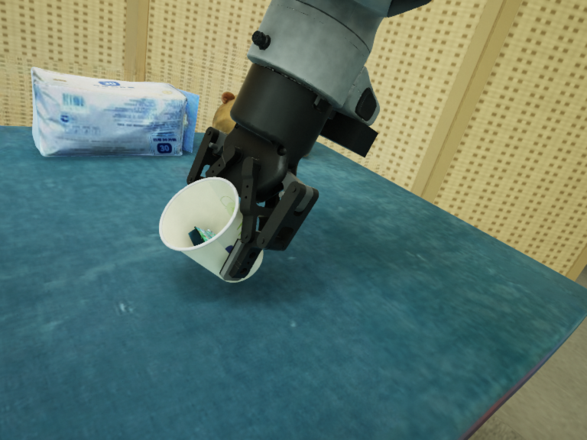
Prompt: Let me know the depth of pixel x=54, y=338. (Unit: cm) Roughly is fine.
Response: 28

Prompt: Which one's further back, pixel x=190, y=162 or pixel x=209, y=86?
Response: pixel x=209, y=86

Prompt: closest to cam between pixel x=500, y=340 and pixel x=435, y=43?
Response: pixel x=500, y=340

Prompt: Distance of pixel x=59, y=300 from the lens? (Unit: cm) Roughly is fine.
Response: 31

